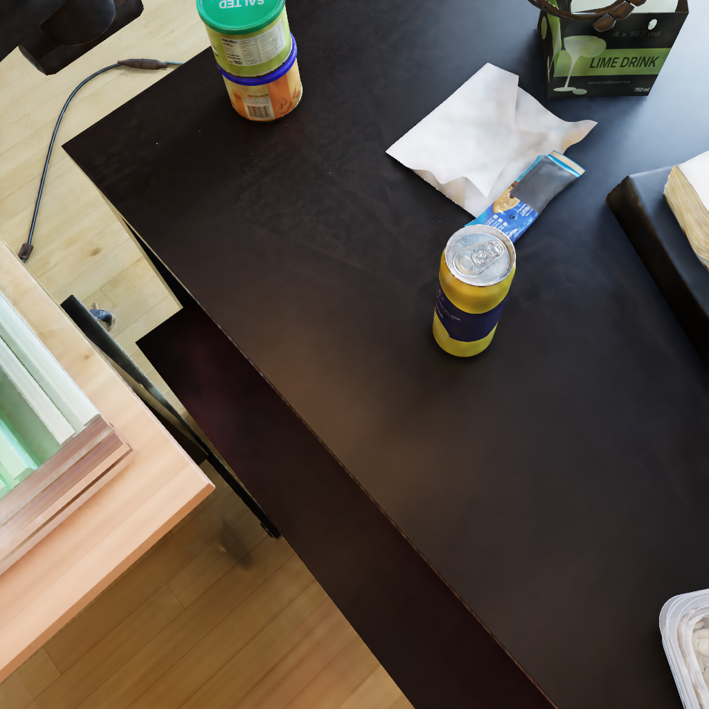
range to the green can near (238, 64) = 26.3 inches.
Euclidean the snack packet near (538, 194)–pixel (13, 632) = 25.3 inches.
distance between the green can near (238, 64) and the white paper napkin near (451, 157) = 9.4 inches.
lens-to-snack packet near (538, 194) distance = 26.5 inches.
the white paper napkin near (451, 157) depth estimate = 27.3 inches.
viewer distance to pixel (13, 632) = 22.7 inches.
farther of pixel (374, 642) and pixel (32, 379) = Pixel (374, 642).
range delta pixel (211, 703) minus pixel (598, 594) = 25.5 inches.
